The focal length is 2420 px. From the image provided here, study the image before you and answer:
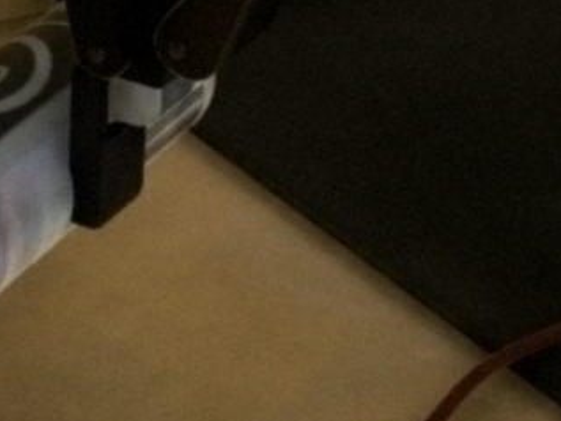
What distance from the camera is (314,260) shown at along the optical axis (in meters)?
0.578

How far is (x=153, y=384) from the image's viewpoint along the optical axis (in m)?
0.523

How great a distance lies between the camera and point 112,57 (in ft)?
1.585

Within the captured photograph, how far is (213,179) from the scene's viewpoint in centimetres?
61.0

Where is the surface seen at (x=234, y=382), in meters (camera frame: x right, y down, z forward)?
(-0.010, 0.038, 0.527)

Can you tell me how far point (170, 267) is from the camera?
569mm

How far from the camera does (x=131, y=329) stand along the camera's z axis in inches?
21.36

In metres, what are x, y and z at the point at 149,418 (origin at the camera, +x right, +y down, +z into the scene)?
(-0.028, 0.044, 0.512)

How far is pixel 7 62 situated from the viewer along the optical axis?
514 mm

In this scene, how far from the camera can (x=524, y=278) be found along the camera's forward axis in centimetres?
57.2

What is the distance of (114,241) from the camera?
57.8cm
